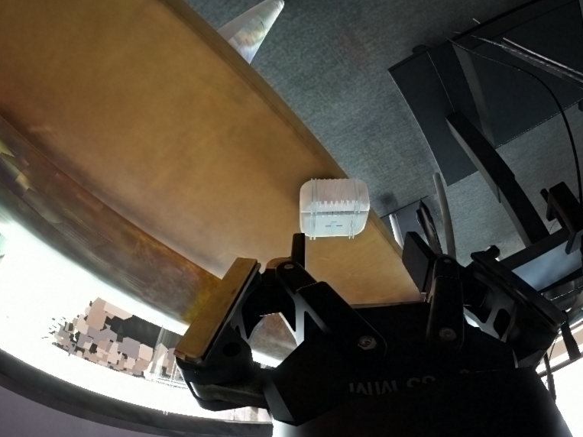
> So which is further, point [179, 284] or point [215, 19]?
point [215, 19]
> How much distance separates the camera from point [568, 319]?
20.2 cm
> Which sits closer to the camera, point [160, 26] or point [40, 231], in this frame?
point [160, 26]
